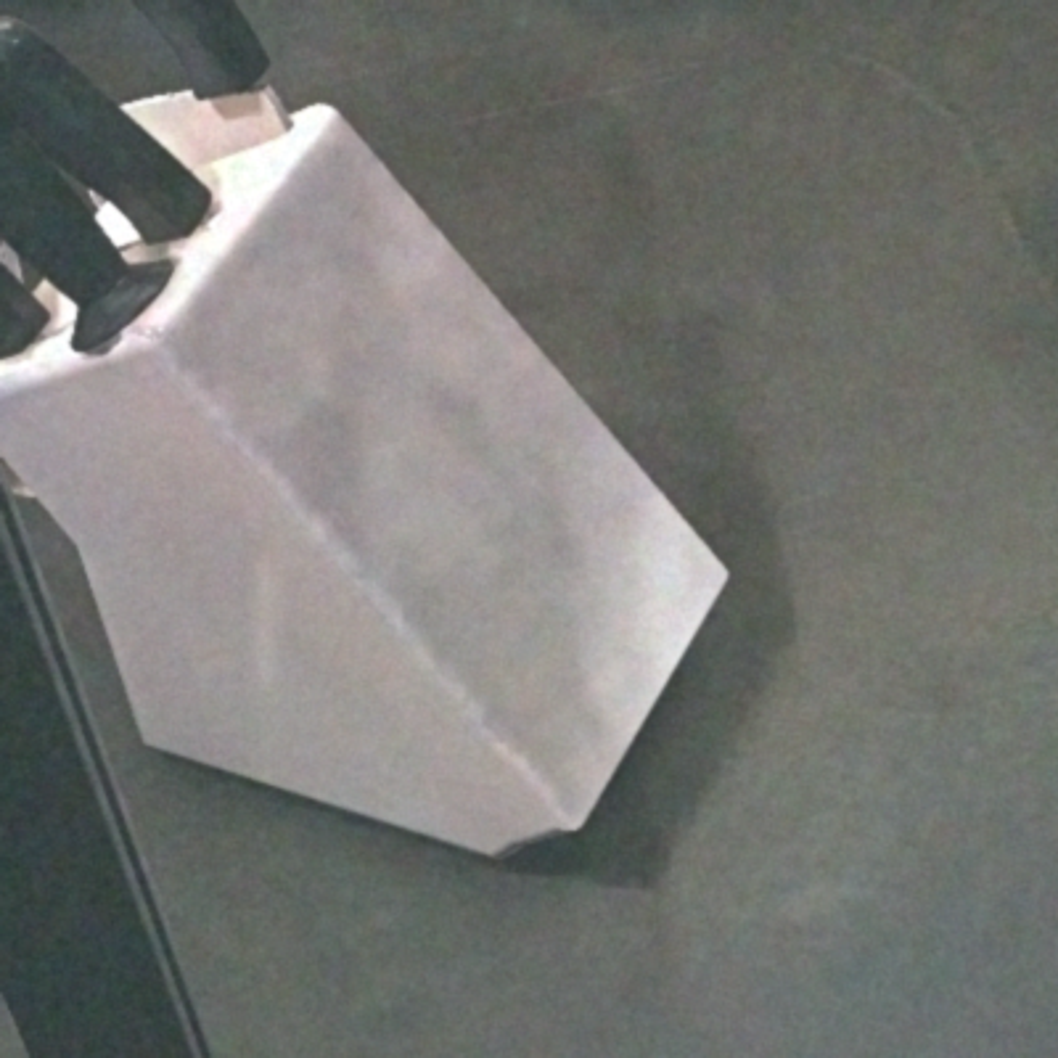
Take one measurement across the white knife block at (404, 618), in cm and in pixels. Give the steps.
Physical span ~ 13.6 cm
Edge pixels: (144, 312), (581, 827)
Apparent span = sqrt((581 - 144)**2 + (827 - 312)**2) = 675 px
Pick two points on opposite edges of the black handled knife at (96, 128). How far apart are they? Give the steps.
Physical span ~ 1.6 cm
Edge pixels: (61, 166), (117, 106)
Apparent span = sqrt((117 - 61)**2 + (166 - 106)**2) = 82 px
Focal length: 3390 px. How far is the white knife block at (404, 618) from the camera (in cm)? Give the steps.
Distance = focal length * physical span / apparent span = 3390 * 13.6 / 675 = 68.3 cm
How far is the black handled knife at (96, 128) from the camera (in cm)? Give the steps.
Distance = focal length * physical span / apparent span = 3390 * 1.6 / 82 = 66.1 cm
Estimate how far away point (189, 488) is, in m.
0.643
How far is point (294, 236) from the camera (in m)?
0.643
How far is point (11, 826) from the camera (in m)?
0.412
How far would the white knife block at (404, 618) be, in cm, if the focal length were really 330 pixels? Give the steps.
Distance = focal length * physical span / apparent span = 330 * 13.6 / 675 = 6.6 cm
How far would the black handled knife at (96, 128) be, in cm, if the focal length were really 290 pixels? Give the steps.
Distance = focal length * physical span / apparent span = 290 * 1.6 / 82 = 5.7 cm
